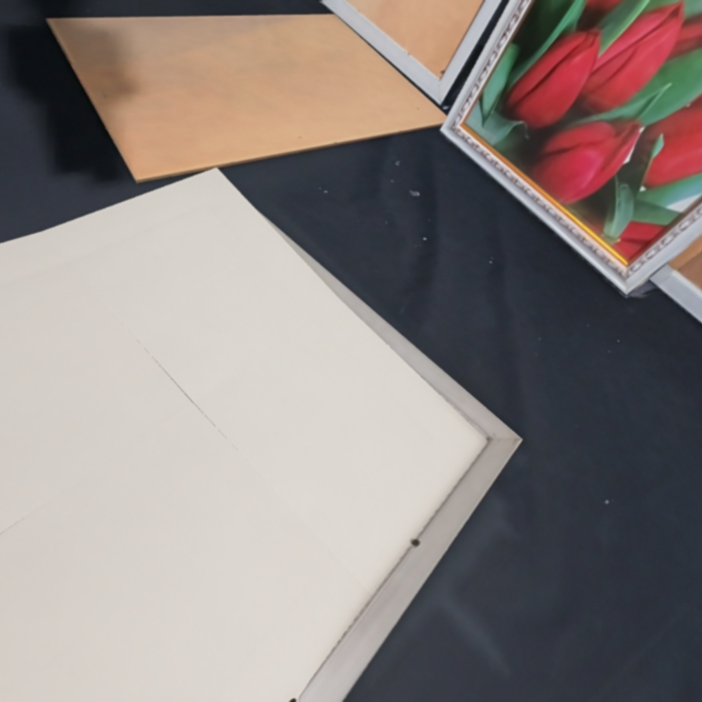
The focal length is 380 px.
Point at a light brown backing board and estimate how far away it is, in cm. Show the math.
Location: (252, 71)
Edges: (90, 100), (424, 95)
Size in pixels = sqrt((424 - 90)^2 + (100 - 95)^2) = 334 px
Physical size: about 44.8 cm
Distance = focal length * physical size / size in pixels = 380 * 44.8 / 334 = 51.0 cm
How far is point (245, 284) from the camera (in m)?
0.315
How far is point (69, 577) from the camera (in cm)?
20.0
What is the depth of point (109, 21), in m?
0.531
